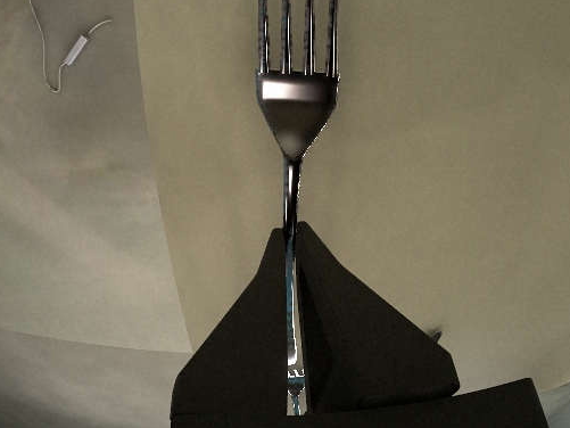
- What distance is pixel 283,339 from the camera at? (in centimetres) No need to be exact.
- 7 cm.
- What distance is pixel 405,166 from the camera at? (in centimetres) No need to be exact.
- 15 cm.
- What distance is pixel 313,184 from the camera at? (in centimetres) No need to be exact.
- 16 cm.
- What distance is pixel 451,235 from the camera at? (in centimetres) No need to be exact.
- 18 cm.
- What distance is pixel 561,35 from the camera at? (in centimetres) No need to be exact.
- 11 cm.
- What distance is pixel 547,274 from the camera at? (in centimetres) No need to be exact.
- 22 cm.
